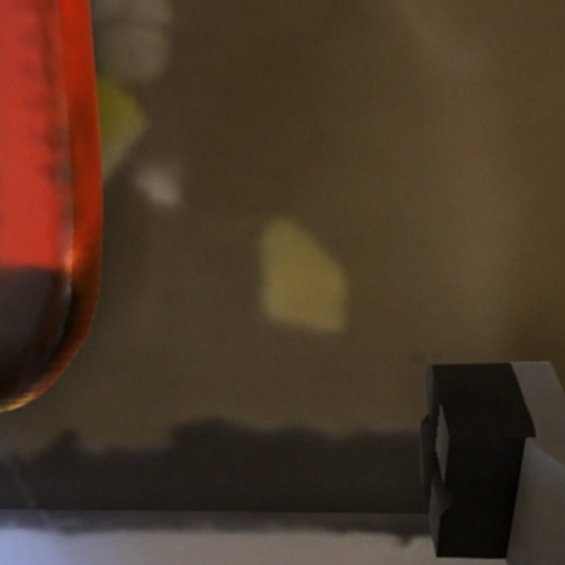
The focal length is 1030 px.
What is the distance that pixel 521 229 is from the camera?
144 mm

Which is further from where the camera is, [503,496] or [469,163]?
[469,163]

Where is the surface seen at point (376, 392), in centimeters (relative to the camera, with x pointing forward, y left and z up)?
(14.9, -1.4, -1.6)

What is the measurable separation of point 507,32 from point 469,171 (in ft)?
0.062

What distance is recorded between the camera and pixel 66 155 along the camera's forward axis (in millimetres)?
129

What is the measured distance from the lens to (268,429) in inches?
5.91

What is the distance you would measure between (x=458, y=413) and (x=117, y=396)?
0.056 m

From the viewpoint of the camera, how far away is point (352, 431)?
150 mm

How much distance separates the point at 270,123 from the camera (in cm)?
14.2

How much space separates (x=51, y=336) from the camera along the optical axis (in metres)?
0.133

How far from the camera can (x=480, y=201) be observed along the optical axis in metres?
0.144

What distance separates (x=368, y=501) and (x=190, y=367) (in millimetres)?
33

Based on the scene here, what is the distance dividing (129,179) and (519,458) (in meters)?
0.066

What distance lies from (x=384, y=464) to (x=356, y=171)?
4.3 cm

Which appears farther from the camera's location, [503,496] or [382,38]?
[382,38]

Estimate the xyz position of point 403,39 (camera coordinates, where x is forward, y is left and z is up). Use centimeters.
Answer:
(13.9, -1.6, 3.3)

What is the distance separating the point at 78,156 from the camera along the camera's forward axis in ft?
0.427

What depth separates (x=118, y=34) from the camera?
14.0cm

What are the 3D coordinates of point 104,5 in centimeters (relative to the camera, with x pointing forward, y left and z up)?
(13.9, 2.4, 3.7)

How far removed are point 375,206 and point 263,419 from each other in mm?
35

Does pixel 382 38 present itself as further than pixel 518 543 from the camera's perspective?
Yes
